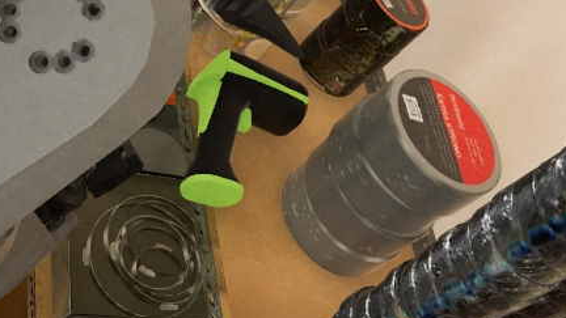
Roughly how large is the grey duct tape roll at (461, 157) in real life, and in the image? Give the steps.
True span ~ 14.5 cm
Edges: (380, 87), (477, 200)
Span in the image = sqrt((477 - 380)**2 + (200 - 87)**2) = 149 px
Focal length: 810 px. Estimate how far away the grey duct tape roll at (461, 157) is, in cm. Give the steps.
Distance from the camera = focal length * true span / span in the image = 810 * 14.5 / 149 = 78.8 cm
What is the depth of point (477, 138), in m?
0.842
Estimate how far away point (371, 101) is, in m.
0.830
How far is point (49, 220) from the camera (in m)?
0.753
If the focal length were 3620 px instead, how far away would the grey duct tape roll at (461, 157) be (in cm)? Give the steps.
Distance from the camera = focal length * true span / span in the image = 3620 * 14.5 / 149 = 352.3 cm
